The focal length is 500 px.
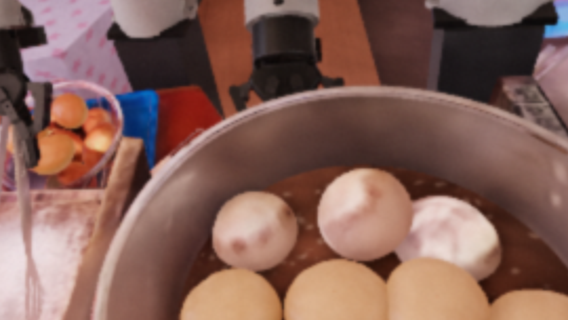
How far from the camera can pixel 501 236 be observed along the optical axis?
0.425 m

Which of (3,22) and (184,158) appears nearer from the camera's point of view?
(184,158)

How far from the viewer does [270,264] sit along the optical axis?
41.7 centimetres

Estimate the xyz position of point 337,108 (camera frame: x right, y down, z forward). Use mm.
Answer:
(45, -49, 470)

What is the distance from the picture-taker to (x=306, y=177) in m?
0.477

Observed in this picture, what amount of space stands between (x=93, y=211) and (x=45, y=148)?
0.181 meters

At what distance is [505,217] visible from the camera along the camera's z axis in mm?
435

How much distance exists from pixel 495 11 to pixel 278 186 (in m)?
0.537

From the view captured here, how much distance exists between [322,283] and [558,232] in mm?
179

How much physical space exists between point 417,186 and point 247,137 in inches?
6.01

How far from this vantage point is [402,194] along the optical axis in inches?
16.27

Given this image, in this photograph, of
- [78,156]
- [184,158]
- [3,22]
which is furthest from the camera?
[78,156]

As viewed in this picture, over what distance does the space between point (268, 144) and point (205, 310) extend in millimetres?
166

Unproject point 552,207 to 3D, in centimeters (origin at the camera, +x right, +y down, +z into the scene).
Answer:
(19.3, 3.2, 41.8)

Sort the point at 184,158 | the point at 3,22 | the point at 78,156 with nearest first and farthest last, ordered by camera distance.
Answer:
the point at 184,158
the point at 3,22
the point at 78,156

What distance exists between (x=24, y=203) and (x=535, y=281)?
1.633 ft

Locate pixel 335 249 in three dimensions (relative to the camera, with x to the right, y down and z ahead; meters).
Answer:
(0.037, 0.070, 0.421)

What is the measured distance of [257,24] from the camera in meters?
0.573

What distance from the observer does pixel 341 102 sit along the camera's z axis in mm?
468

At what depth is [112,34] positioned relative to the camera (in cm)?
94.3

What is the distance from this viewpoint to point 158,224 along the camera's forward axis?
1.348ft
